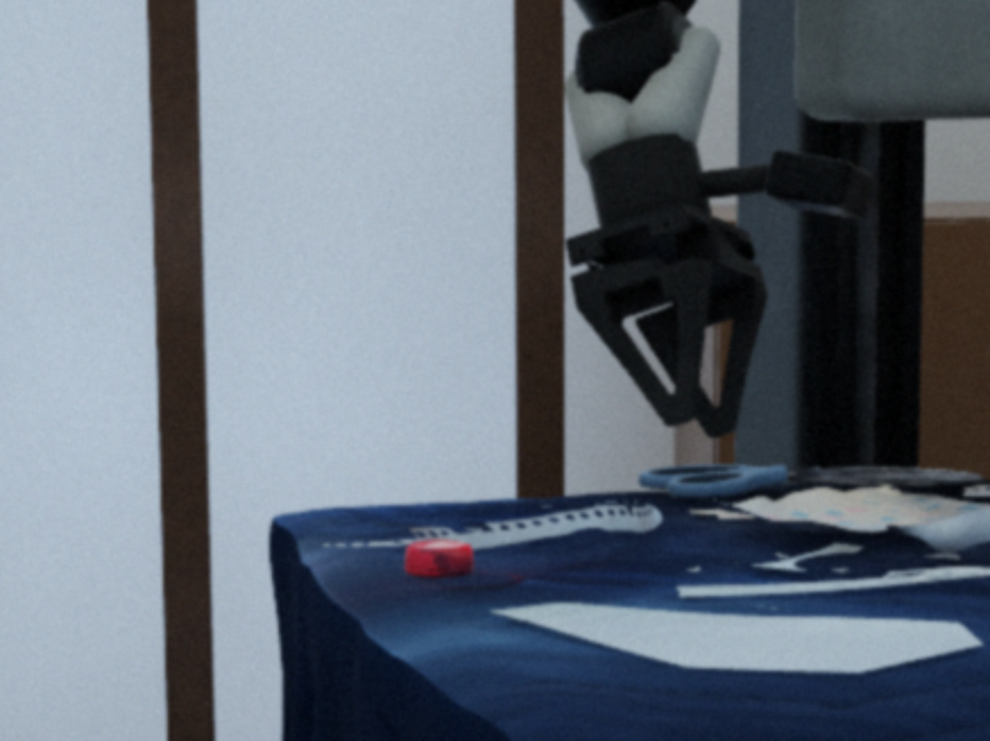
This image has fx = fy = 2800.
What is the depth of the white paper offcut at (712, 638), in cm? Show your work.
True size ≈ 18.3 cm
Edge pixels: (557, 631), (955, 651)
Size in the image = √((955 − 557)² + (651 − 631)²) = 399 px
Depth = focal length × true size / size in the image = 2800 × 18.3 / 399 = 128.4 cm
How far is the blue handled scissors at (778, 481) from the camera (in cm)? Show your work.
True size ≈ 22.0 cm
Edge pixels: (639, 481), (983, 481)
Size in the image = 983 − 639 = 344 px
Depth = focal length × true size / size in the image = 2800 × 22.0 / 344 = 179.1 cm
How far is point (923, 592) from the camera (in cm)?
141.5
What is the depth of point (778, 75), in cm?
200.0
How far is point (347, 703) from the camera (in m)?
1.416
